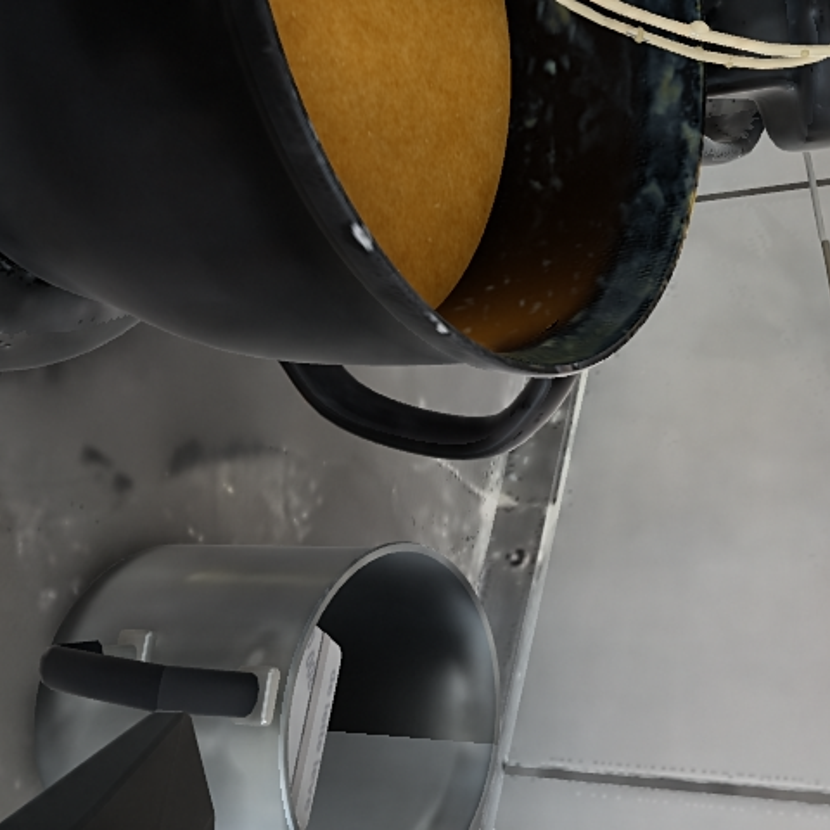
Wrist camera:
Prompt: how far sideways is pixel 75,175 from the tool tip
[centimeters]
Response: 14.3 cm left.

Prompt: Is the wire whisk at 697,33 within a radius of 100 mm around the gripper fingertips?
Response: No.

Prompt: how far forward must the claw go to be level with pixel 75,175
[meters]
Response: 0.227 m.

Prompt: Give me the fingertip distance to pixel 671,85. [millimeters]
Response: 387 mm.

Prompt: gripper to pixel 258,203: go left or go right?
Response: Left.

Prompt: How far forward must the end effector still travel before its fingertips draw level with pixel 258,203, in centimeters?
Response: 20.8 cm.

